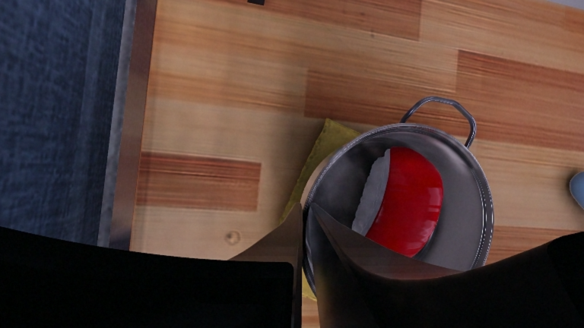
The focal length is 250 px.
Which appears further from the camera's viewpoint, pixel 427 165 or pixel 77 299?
pixel 427 165

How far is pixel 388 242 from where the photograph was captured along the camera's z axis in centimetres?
11.7

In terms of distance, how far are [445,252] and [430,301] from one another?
0.481ft

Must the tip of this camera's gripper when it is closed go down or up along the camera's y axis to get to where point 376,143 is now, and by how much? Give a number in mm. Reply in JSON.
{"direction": "up", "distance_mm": 33}

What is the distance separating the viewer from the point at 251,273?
21 mm

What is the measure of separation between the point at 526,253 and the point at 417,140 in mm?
129

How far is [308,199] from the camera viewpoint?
105 millimetres

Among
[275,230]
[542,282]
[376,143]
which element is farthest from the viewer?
[376,143]

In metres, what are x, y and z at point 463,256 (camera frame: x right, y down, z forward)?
(0.091, 0.049, 0.133)

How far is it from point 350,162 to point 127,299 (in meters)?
0.123

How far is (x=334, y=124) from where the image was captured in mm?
155

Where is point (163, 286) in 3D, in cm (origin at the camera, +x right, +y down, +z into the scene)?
(-1.7, 1.7, 3.4)

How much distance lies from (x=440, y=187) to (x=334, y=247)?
8.5cm

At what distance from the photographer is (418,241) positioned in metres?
0.118

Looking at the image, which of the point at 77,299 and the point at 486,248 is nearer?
the point at 77,299

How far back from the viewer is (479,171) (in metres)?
0.122

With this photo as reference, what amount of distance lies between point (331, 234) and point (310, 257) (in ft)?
0.243

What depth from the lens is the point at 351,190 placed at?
140 millimetres

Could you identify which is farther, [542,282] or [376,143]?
[376,143]

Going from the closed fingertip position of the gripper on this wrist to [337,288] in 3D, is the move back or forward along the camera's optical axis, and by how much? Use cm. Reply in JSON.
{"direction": "back", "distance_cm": 6.5}

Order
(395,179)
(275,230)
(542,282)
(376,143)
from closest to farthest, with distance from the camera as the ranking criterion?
(542,282) → (275,230) → (395,179) → (376,143)

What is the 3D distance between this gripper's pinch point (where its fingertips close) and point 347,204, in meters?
0.031

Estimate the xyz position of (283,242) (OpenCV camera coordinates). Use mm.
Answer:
(-2, 20, 62)

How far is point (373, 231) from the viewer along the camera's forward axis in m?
0.116

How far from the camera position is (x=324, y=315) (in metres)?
0.080

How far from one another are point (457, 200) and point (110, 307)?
0.158 meters

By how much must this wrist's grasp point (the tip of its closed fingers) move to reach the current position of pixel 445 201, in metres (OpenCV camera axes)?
(0.084, 0.000, 0.025)
